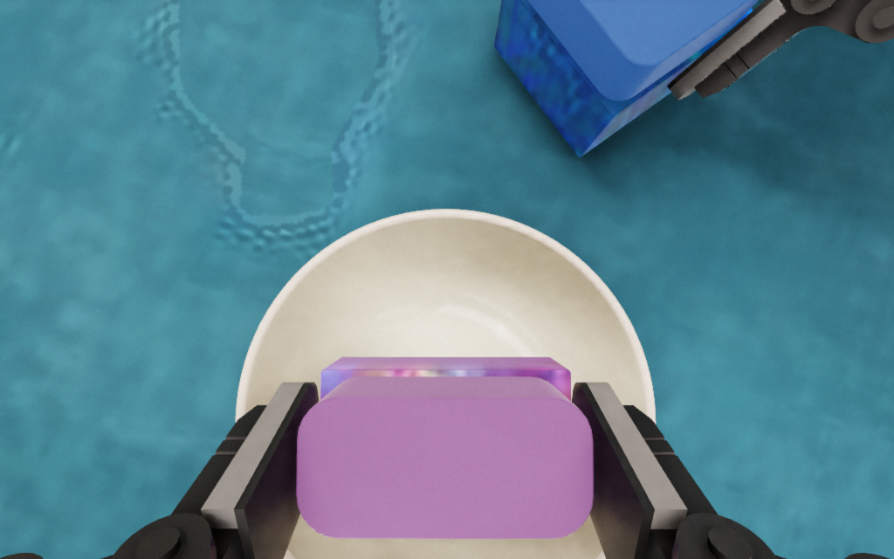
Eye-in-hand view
<question>What would you say the width of the purple block at 416,428 is?</question>
<answer>5.8 cm</answer>
<question>What distance is the purple block at 416,428 from the camera at?</question>
<answer>8.4 cm</answer>
